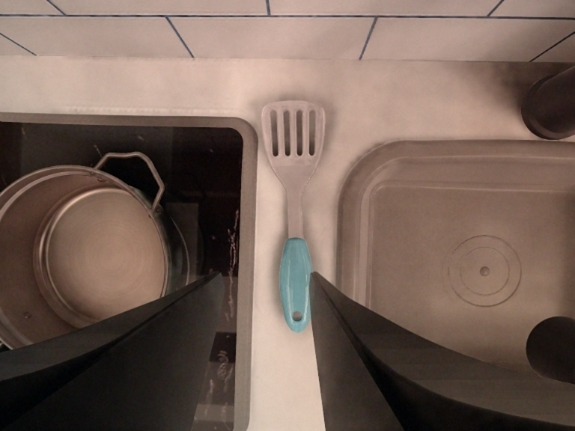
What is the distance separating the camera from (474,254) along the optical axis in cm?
22.8

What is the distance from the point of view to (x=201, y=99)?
171mm

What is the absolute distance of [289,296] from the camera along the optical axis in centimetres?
15.8

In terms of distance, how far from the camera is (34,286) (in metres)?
0.163

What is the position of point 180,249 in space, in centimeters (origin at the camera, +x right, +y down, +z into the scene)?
(-6.1, 1.9, 16.0)

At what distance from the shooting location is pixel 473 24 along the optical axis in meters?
0.134

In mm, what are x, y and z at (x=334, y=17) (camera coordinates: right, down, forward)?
(22, -93, 132)

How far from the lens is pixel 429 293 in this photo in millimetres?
229

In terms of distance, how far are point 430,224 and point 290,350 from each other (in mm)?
149

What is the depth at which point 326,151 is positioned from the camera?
168 millimetres

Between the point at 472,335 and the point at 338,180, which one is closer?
the point at 338,180

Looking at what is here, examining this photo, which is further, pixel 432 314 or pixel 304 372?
pixel 432 314

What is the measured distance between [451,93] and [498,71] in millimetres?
30

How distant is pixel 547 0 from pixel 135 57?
21.0 centimetres

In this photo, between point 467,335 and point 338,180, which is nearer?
point 338,180

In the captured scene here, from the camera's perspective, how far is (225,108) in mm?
170

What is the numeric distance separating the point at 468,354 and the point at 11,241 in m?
0.322
